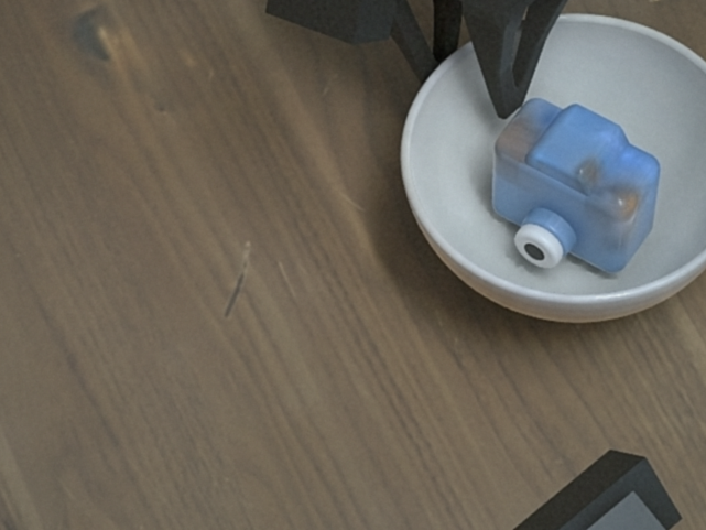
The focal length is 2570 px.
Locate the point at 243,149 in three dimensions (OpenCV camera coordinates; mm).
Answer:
(-48, -51, 1127)

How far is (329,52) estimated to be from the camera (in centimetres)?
115.2

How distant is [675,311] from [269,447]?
0.592 feet

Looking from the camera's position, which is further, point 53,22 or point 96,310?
point 53,22

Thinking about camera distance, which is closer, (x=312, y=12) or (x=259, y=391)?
(x=312, y=12)

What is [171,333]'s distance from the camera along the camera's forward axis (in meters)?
1.080

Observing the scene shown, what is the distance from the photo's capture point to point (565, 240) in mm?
1054

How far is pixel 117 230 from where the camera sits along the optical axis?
110.7 cm

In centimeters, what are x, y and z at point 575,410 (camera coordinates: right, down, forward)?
(9.1, 6.0, 105.4)

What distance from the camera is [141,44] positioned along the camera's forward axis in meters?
1.158

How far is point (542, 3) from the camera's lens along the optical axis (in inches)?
41.72

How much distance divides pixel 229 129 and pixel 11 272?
116 mm

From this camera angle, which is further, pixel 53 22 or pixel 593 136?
pixel 53 22

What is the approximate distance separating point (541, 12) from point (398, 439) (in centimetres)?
18.5

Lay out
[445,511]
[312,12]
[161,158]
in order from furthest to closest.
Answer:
[161,158], [445,511], [312,12]

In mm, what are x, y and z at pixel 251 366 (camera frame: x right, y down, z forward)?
(-42, 42, 1070)

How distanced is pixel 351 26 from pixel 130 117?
8.07 inches

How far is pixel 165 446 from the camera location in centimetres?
105.2

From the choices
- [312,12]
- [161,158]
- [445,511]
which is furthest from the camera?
[161,158]

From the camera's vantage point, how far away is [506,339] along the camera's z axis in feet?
3.519

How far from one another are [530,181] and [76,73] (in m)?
0.227

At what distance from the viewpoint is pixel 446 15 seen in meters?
1.085

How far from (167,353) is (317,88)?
147mm
